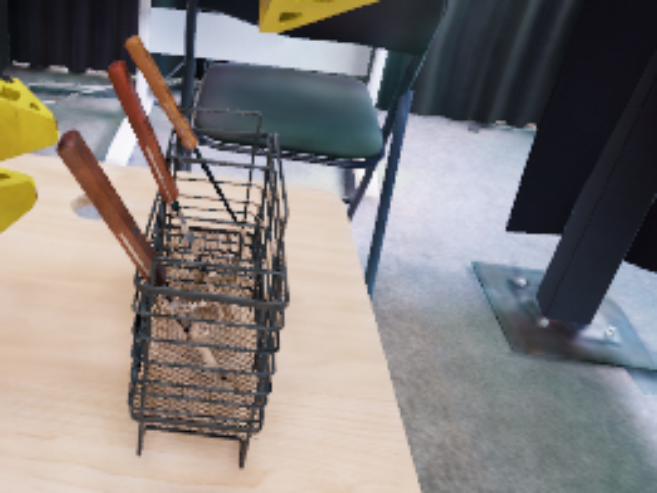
The distance separating the brown-handled knife @ (179,116) and the black wire utensil holder @ (207,428) is roughly 22 cm.
The camera sees the brown-handled knife @ (179,116) at a depth of 45 cm.
The direct distance between the spot at (265,89) and the spot at (560,290) works out to 77 cm.
Of the two, the spot at (560,290) and the black wire utensil holder @ (207,428), the farther is the spot at (560,290).
The spot at (494,310) is at a depth of 160 cm.
In camera coordinates, the spot at (124,476) has a depth of 37 cm.
